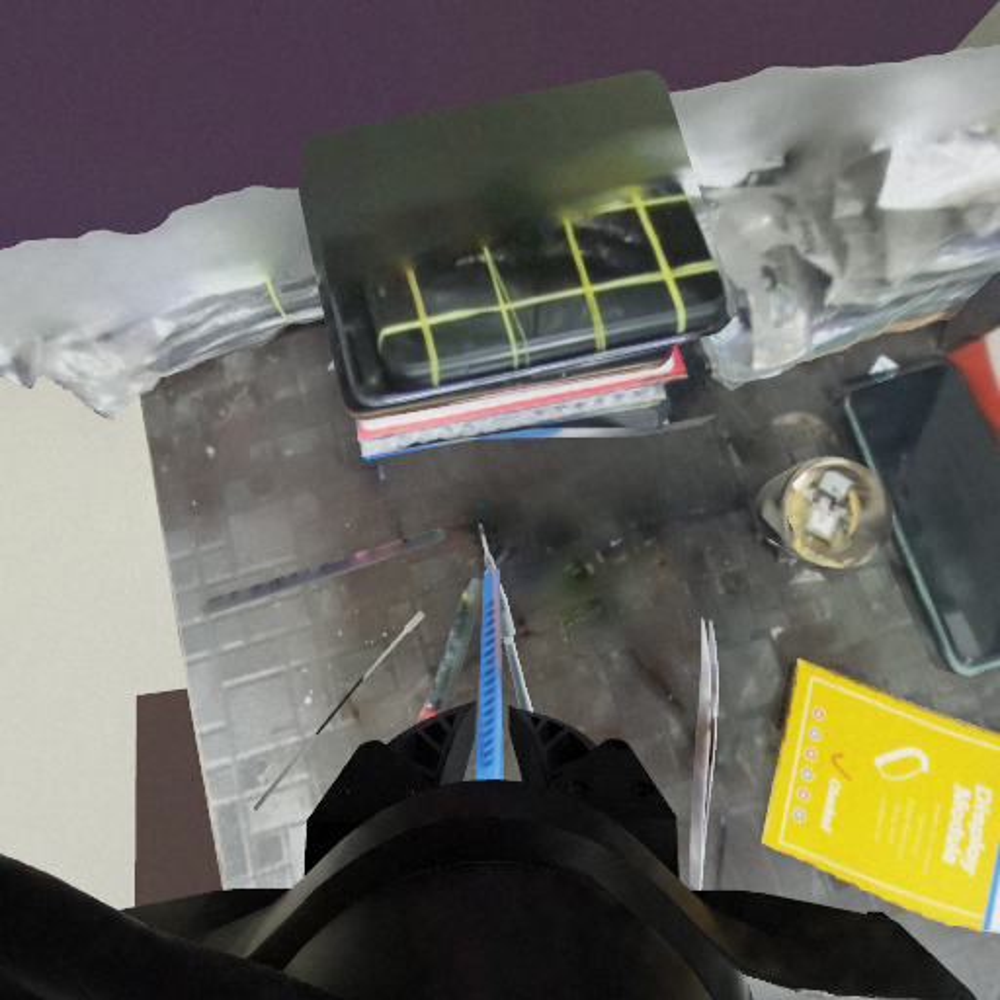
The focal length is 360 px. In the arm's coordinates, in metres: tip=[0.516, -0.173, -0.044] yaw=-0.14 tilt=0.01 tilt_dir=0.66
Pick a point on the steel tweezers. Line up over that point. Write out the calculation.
Steel tweezers: at (708, 735)
Going straight down, the gripper lands at: (493, 694)
Error right in the image ≈ 0.111 m
Error up in the image ≈ -0.022 m
Image right, in the arm's axes = (cos(yaw), sin(yaw)) = (cos(-0.14), sin(-0.14)) = (0.990, -0.140)
Image up, in the arm's axes = (-sin(yaw), cos(yaw)) = (0.140, 0.990)
Move = error right · image right + error up · image up = 0.111 · (0.990, -0.140) + (-0.022) · (0.140, 0.990) = (0.107, -0.037) m
New position = tip + move = (0.516, -0.173) + (0.107, -0.037) = (0.623, -0.210) m
Length of the move = √(0.107² + (-0.037)²) = 0.113 m
Lined up to begin with (within 0.02 m)? 0.113 ≥ 0.02, so no
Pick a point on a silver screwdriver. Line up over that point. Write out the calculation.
Silver screwdriver: at (518, 680)
Going straight down, the gripper lands at: (493, 694)
Error right in the image ≈ 0.012 m
Error up in the image ≈ 0.005 m
Image right, in the arm's axes = (cos(yaw), sin(yaw)) = (cos(-0.14), sin(-0.14)) = (0.990, -0.140)
Image up, in the arm's axes = (-sin(yaw), cos(yaw)) = (0.140, 0.990)
Move = error right · image right + error up · image up = 0.012 · (0.990, -0.140) + 0.005 · (0.140, 0.990) = (0.013, 0.003) m
New position = tip + move = (0.516, -0.173) + (0.013, 0.003) = (0.529, -0.170) m
Length of the move = √(0.013² + 0.003²) = 0.013 m
Lined up to begin with (within 0.02 m)? 0.013 < 0.02, so yes
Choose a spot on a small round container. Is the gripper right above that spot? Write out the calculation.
Small round container: at (842, 493)
Going straight down, the gripper lands at: (493, 694)
Error right in the image ≈ 0.187 m
Error up in the image ≈ 0.104 m
Image right, in the arm's axes = (cos(yaw), sin(yaw)) = (cos(-0.14), sin(-0.14)) = (0.990, -0.140)
Image up, in the arm's axes = (-sin(yaw), cos(yaw)) = (0.140, 0.990)
Move = error right · image right + error up · image up = 0.187 · (0.990, -0.140) + 0.104 · (0.140, 0.990) = (0.200, 0.077) m
New position = tip + move = (0.516, -0.173) + (0.200, 0.077) = (0.716, -0.096) m
Length of the move = √(0.200² + 0.077²) = 0.214 m
Lined up (within 0.02 m)? 0.214 ≥ 0.02, so no
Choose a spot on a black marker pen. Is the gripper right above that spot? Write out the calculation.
Black marker pen: at (456, 643)
Going straight down, the gripper lands at: (493, 694)
Error right in the image ≈ -0.021 m
Error up in the image ≈ 0.024 m
Image right, in the arm's axes = (cos(yaw), sin(yaw)) = (cos(-0.14), sin(-0.14)) = (0.990, -0.140)
Image up, in the arm's axes = (-sin(yaw), cos(yaw)) = (0.140, 0.990)
Move = error right · image right + error up · image up = -0.021 · (0.990, -0.140) + 0.024 · (0.140, 0.990) = (-0.017, 0.027) m
New position = tip + move = (0.516, -0.173) + (-0.017, 0.027) = (0.499, -0.146) m
Length of the move = √((-0.017)² + 0.027²) = 0.032 m
Lined up (within 0.02 m)? 0.032 ≥ 0.02, so no
